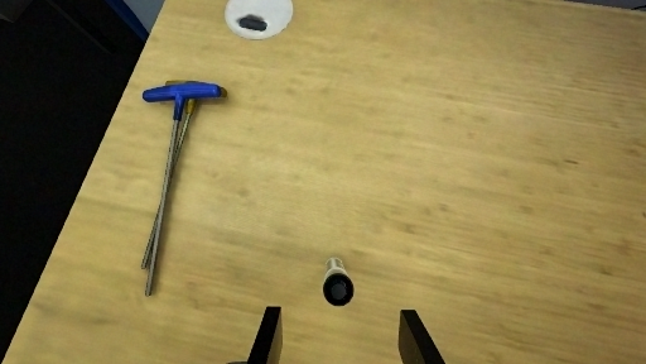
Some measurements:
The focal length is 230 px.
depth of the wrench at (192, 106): 29.0 cm
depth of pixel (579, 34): 31.3 cm
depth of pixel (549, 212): 26.0 cm
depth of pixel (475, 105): 29.2 cm
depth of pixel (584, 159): 27.3 cm
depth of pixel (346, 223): 26.2 cm
